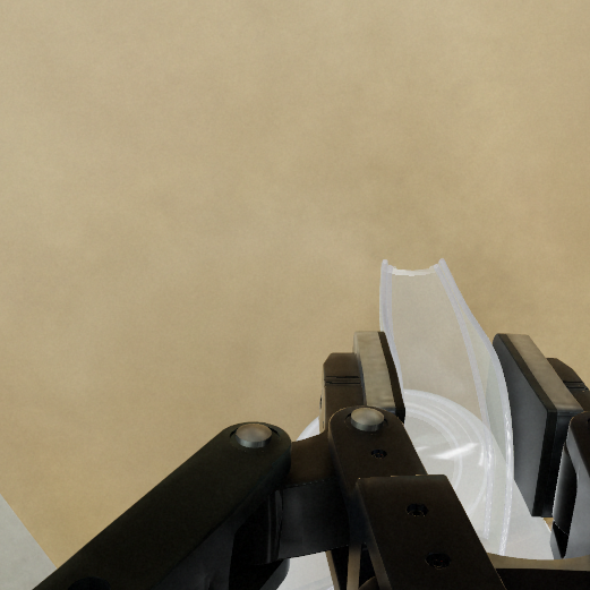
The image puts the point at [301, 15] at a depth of twenty-one centimetres.
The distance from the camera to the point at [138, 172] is twenty-two centimetres.
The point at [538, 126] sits twenty-two centimetres from the camera.
